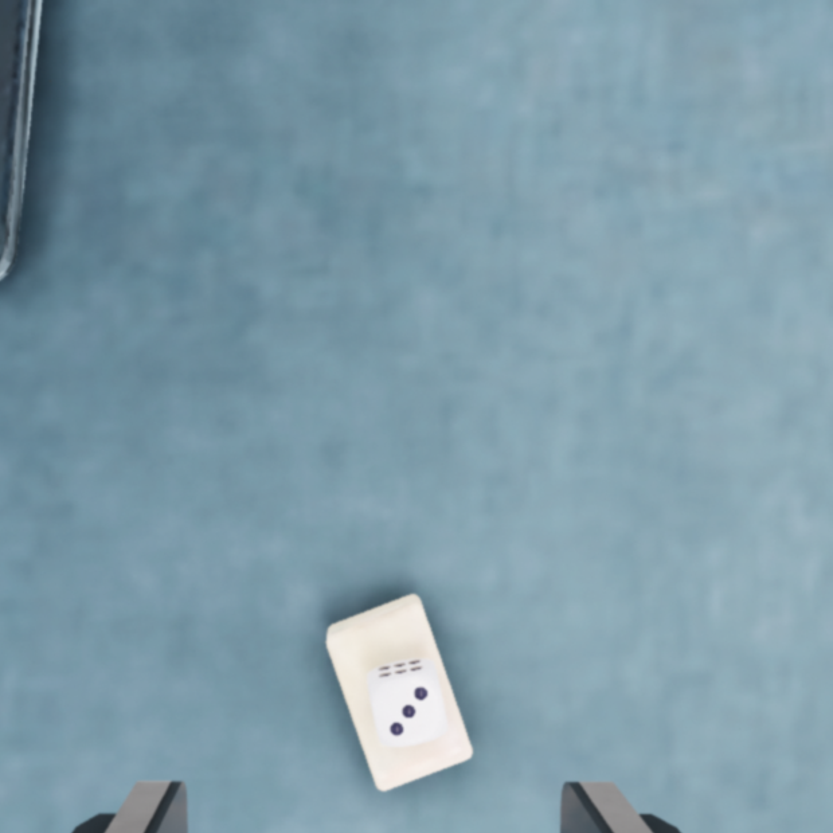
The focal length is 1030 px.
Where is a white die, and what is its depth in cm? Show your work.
Pixel: (417, 697)
Edge pixels: (372, 709), (441, 696)
Span in the image = sqrt((441 - 372)**2 + (709 - 696)**2) = 70 px
Real span ~ 1.7 cm
Depth = focal length * real span / span in the image = 1030 * 1.7 / 70 = 25.0 cm
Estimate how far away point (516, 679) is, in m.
0.27
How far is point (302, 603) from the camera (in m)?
0.27
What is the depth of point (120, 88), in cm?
25.9
